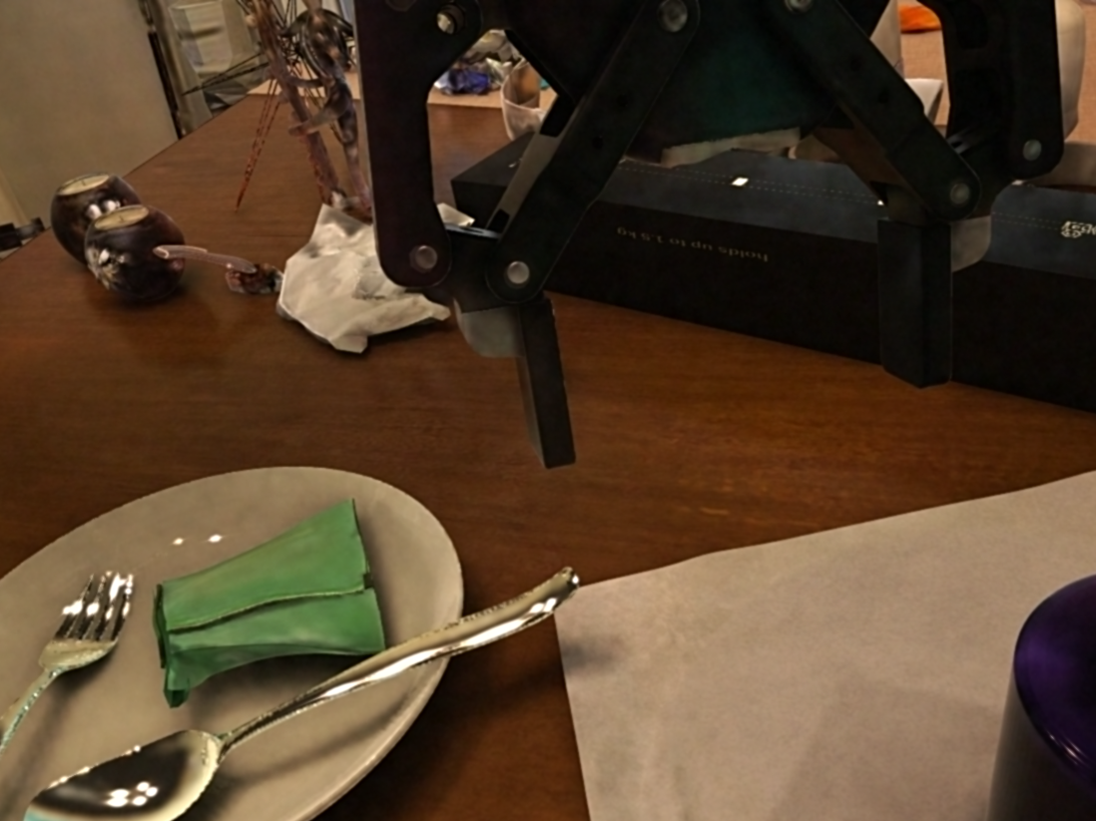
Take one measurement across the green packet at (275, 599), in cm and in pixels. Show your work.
True size ≈ 8.7 cm
Edge pixels: (154, 632), (371, 574)
Apparent size = sqrt((371 - 154)^2 + (632 - 574)^2) = 225 px
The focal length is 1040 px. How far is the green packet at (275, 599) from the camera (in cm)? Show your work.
Distance = focal length * true size / apparent size = 1040 * 8.7 / 225 = 40.2 cm
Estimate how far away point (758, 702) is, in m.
0.38
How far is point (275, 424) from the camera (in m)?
0.57
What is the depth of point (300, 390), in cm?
60.1
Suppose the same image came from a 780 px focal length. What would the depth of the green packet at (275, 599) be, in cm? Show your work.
Distance = focal length * true size / apparent size = 780 * 8.7 / 225 = 30.2 cm
